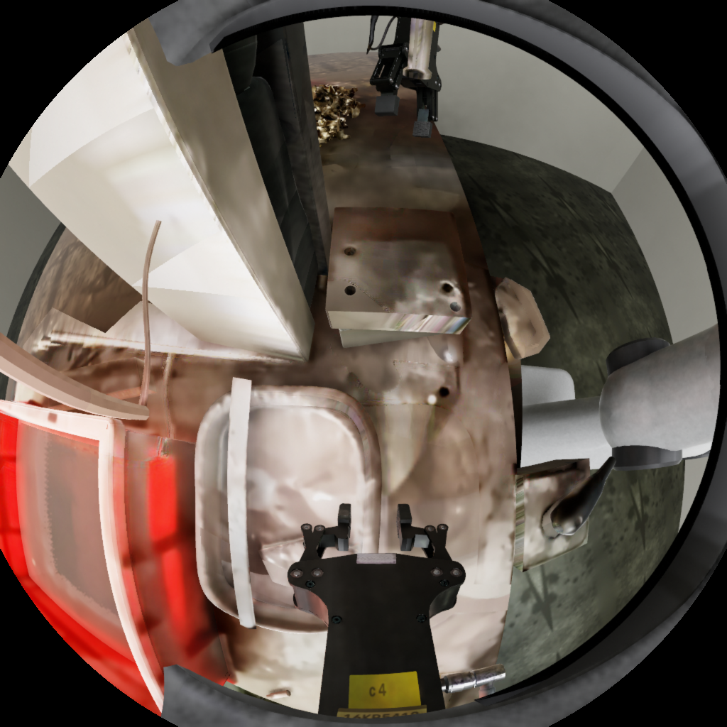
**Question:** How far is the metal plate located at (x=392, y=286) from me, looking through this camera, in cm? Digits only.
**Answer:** 21.0

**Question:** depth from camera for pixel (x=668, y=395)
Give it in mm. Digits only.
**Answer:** 155

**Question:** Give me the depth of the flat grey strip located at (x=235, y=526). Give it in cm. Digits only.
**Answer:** 17.4

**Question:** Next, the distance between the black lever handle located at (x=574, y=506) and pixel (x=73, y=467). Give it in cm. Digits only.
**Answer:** 50.1

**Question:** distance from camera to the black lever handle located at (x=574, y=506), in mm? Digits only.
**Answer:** 173

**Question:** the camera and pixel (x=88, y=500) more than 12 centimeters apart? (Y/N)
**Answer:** Y

